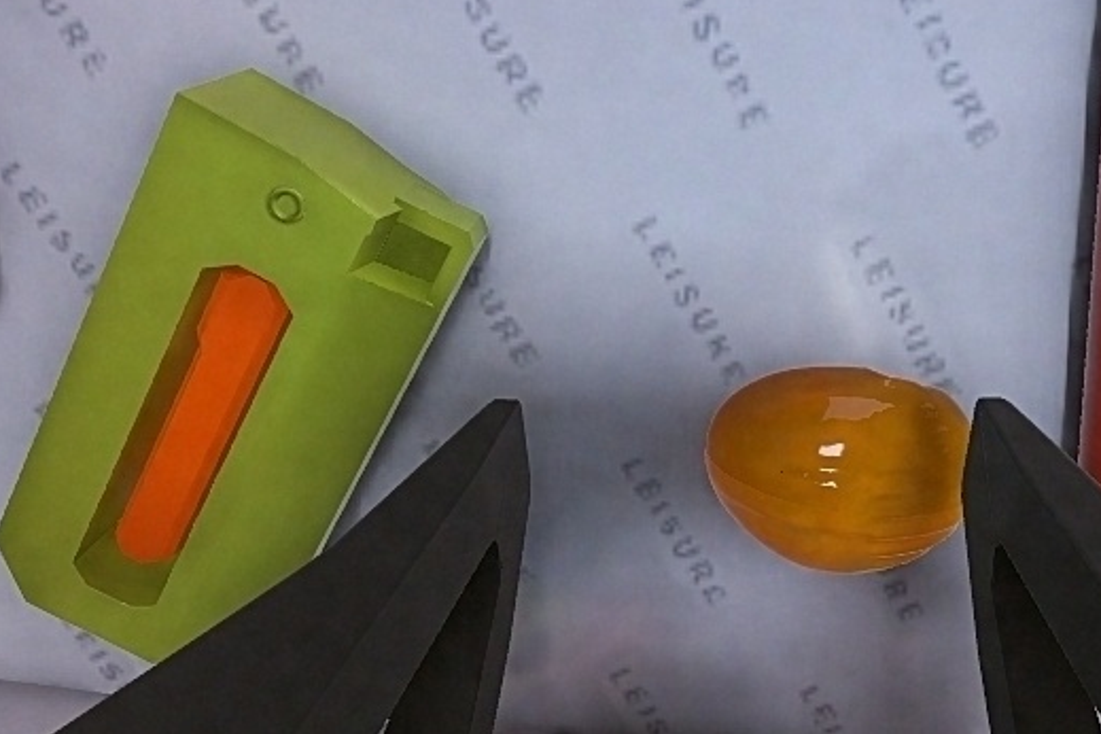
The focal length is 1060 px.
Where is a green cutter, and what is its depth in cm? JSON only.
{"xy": [319, 308], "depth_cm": 12.0}
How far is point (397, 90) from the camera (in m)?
0.129
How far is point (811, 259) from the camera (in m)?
0.133
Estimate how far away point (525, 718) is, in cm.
15.5
